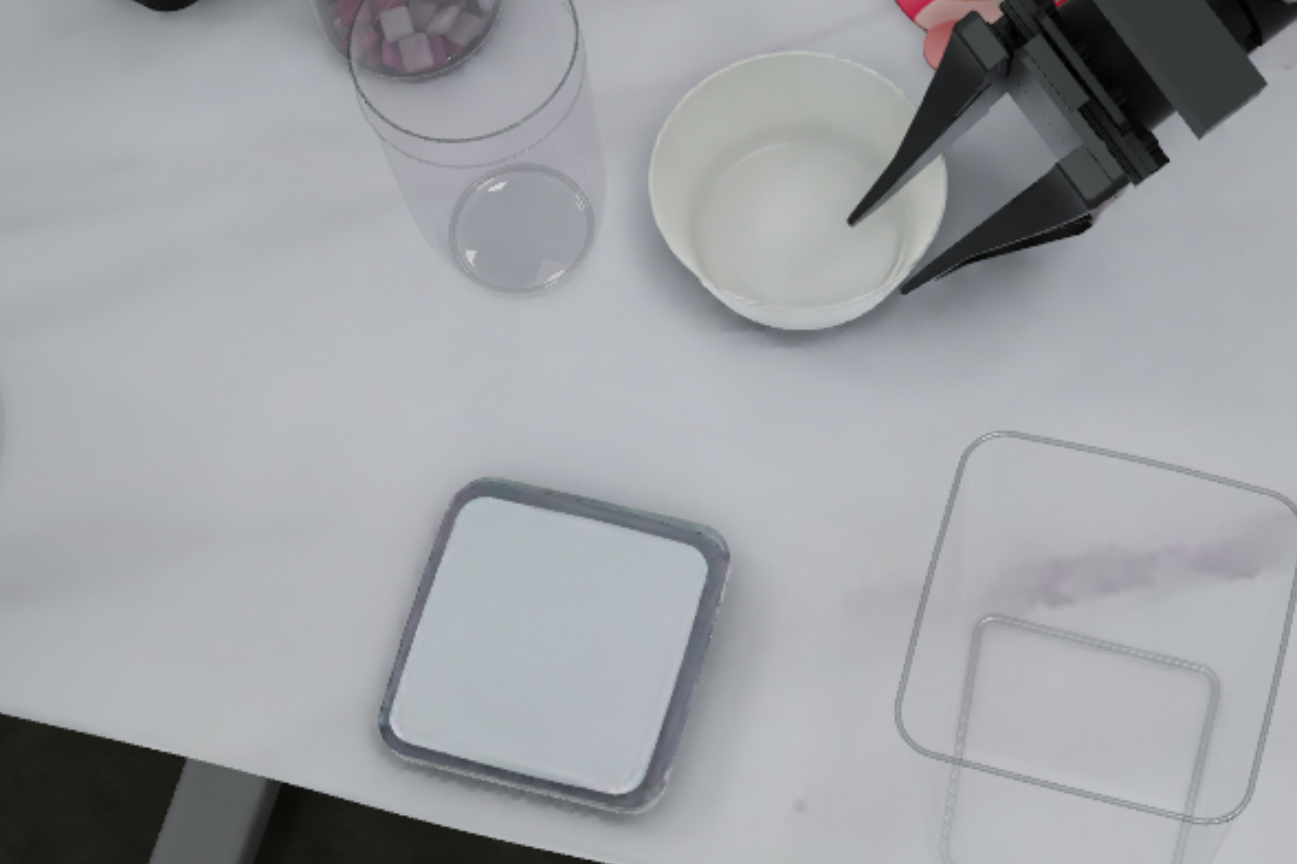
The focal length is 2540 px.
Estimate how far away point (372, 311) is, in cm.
106.2
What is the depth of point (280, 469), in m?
1.042
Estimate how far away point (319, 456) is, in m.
1.043
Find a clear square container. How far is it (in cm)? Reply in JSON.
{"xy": [1034, 682], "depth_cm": 99.6}
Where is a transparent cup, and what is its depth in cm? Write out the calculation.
Pixel: (526, 209)
Edges: (382, 151), (595, 111)
Size in pixels = √((595 − 382)² + (151 − 111)²) = 217 px
Physical size ≈ 8.2 cm
Depth = focal length × physical size / size in pixels = 2540 × 8.2 / 217 = 96.0 cm
